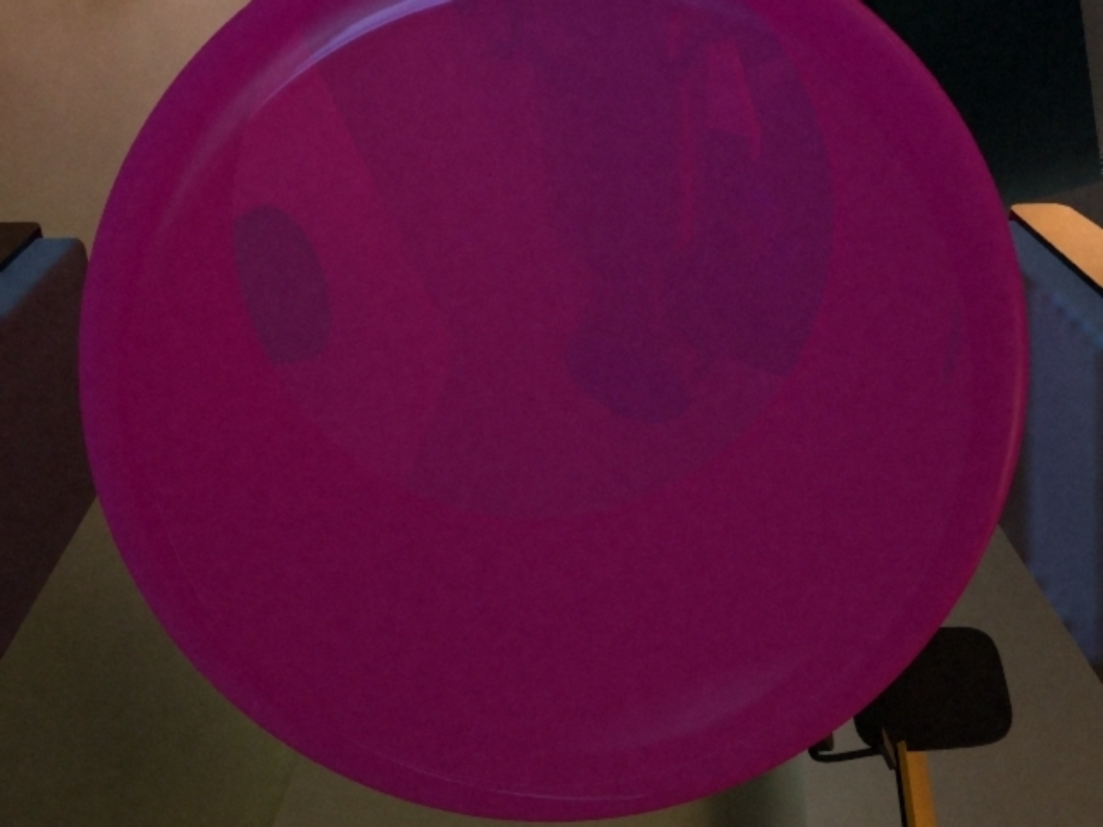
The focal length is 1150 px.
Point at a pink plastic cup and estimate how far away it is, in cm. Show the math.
Location: (507, 565)
Edge pixels: (81, 410), (1025, 410)
Size in pixels = 1025 − 81 = 944 px
Physical size ≈ 5.4 cm
Distance from the camera = focal length × physical size ÷ size in pixels = 1150 × 5.4 ÷ 944 = 6.6 cm
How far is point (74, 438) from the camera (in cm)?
8.0
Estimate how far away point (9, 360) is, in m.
0.070
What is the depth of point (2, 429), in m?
0.069
